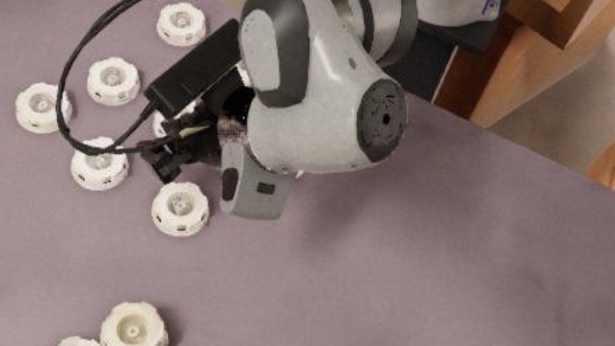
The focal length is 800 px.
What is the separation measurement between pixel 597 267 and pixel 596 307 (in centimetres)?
5.5

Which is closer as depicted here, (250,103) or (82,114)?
(250,103)

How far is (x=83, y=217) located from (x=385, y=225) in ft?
1.153

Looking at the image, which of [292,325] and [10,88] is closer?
[292,325]

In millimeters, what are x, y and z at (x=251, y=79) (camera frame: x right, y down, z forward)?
(-48, -80, 691)

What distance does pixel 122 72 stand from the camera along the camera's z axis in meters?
1.018

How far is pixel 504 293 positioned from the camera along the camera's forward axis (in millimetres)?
943

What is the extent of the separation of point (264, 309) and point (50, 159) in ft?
1.021

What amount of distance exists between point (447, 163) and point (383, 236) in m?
0.146

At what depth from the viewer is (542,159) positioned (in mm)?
1060

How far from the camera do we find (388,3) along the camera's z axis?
2.350 ft

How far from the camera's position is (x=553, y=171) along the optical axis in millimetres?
1051

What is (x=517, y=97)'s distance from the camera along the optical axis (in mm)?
1976

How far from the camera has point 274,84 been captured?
673 millimetres

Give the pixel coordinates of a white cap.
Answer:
(27, 110)

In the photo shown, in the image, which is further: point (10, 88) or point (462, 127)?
point (462, 127)

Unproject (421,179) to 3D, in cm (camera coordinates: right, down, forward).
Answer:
(14.4, 0.9, 101.3)

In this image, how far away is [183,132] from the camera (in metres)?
0.768
